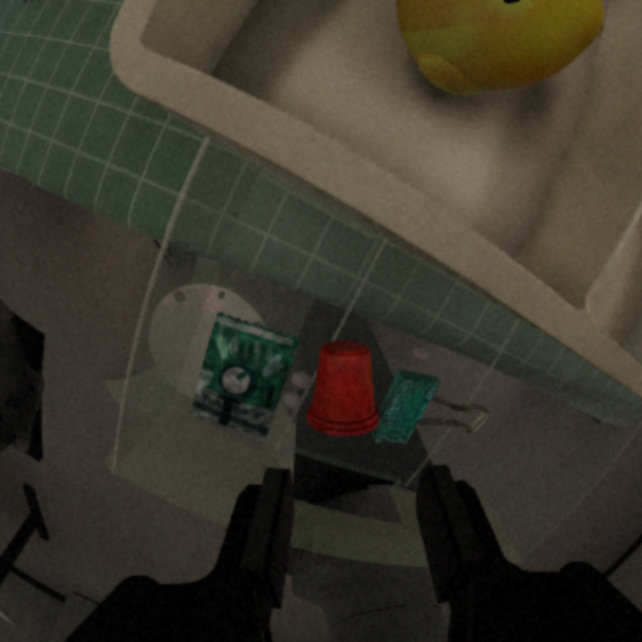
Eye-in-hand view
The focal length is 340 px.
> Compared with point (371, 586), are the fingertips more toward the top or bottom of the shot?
top
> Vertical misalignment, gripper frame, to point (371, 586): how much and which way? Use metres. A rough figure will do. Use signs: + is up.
-0.22
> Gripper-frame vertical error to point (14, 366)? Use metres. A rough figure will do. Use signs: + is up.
-0.05
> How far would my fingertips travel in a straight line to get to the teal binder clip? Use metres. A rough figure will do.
0.06
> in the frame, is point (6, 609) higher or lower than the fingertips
lower
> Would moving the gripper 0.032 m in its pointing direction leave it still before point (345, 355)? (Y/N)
Y
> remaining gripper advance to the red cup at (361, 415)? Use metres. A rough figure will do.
0.04
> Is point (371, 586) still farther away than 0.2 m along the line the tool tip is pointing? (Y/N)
N
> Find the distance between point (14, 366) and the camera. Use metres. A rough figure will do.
0.24
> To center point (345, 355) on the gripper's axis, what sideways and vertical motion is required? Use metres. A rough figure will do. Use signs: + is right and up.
[0.00, 0.03]
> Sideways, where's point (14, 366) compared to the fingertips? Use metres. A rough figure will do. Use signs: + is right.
-0.34
